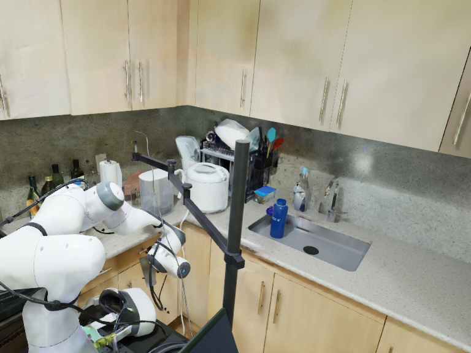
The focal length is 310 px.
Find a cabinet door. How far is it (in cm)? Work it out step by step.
Location: (99, 91)
Endpoints: (65, 57), (129, 55)
Span in the image = √((129 - 65)² + (57 - 55)²) = 64 px
Real span ≈ 31.2 cm
Depth = focal length · real span / span in the image = 310 · 31.2 / 64 = 151.1 cm
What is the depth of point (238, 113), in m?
1.792
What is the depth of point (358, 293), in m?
1.312
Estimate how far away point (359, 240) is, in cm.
178.3
